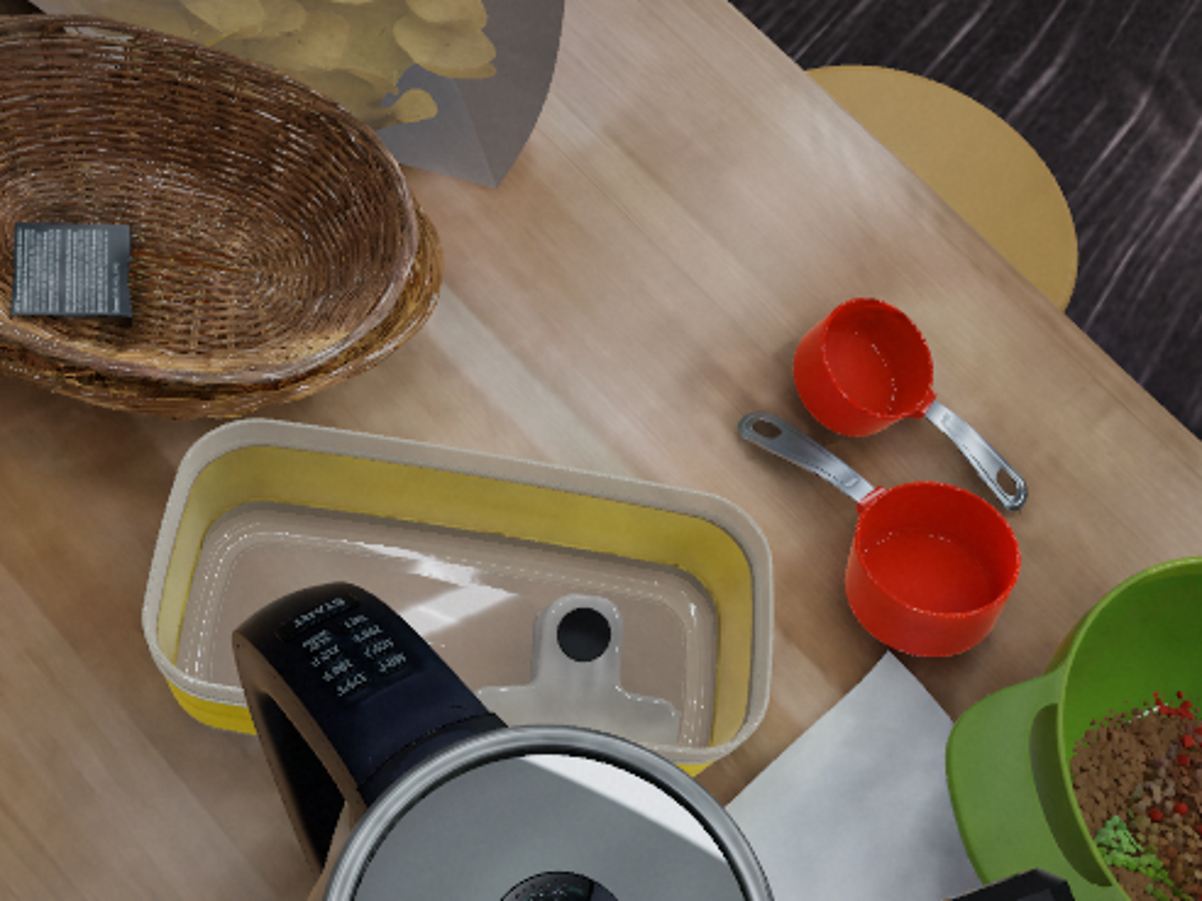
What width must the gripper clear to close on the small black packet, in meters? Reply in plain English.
My estimate is 0.046 metres.
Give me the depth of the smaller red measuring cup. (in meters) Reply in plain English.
Around 0.747 metres.
